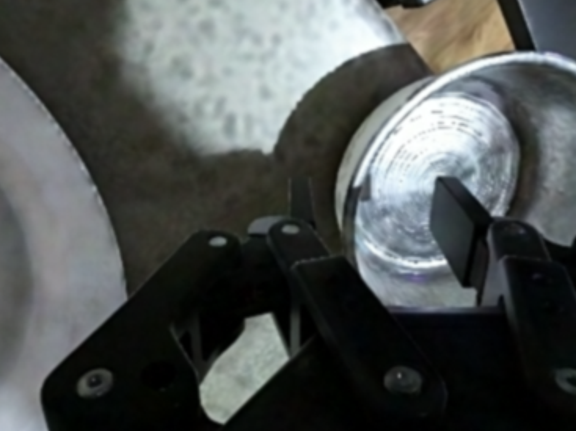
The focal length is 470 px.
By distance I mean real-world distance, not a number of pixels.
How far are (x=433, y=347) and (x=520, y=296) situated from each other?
19 mm

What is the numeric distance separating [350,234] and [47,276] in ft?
0.363

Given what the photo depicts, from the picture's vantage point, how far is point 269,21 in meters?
0.170

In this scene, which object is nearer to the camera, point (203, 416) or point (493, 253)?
point (203, 416)

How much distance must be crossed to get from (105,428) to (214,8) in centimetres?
14.0

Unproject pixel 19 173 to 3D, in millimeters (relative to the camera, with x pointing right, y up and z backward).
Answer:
(-87, 14, -152)

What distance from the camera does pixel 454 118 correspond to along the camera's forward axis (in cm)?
19.7

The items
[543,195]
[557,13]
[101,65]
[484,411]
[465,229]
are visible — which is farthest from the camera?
[557,13]

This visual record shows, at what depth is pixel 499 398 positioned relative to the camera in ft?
0.253

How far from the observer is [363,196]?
0.662ft

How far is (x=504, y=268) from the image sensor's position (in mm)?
100

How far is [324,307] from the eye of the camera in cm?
8.7

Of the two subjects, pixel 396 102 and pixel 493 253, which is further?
pixel 396 102

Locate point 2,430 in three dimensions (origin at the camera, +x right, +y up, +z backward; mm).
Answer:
(-111, -83, -186)

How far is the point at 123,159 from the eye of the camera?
177 millimetres

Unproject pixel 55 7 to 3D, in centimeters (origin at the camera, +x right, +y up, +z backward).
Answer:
(-7.8, 7.0, -15.4)

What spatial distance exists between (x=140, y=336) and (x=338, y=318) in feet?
0.116

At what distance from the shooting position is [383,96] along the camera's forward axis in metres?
0.189

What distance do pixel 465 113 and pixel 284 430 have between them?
16.5 cm

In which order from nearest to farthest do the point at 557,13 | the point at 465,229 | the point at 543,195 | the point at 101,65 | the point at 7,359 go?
1. the point at 465,229
2. the point at 101,65
3. the point at 7,359
4. the point at 543,195
5. the point at 557,13

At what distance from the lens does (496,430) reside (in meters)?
0.072

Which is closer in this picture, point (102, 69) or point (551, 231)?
point (102, 69)

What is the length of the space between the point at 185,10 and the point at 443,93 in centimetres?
10.6
